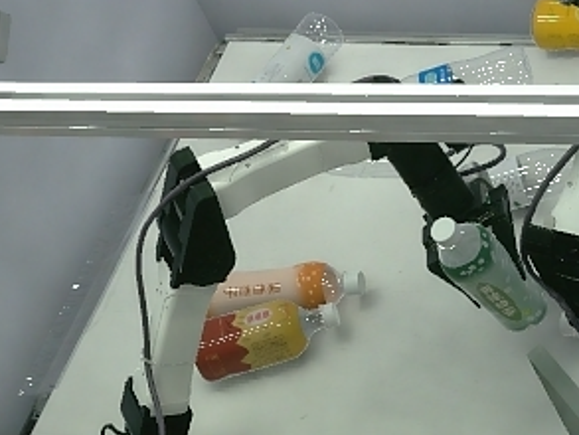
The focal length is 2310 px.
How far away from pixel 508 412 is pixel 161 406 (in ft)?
1.332

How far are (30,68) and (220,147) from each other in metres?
0.317

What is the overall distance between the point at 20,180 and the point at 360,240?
0.446m

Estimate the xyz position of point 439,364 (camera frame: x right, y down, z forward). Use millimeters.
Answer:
(181, 177, 2777)

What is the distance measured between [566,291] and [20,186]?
3.156 ft

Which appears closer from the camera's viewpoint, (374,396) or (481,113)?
(481,113)

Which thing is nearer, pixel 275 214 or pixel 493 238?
pixel 493 238

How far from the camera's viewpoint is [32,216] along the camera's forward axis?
9.887 feet

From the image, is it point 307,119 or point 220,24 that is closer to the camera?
point 307,119

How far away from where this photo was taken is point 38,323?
3.037 m

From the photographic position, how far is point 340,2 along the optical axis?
10.596ft

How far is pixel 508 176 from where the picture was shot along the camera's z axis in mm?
2863

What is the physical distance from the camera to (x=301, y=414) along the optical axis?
2800 mm

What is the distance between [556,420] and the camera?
104.70 inches

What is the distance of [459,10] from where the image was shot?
3.150 meters

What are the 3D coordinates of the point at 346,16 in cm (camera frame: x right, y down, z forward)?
(8.1, -28.3, 324.9)

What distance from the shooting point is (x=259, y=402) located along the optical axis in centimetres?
283.7
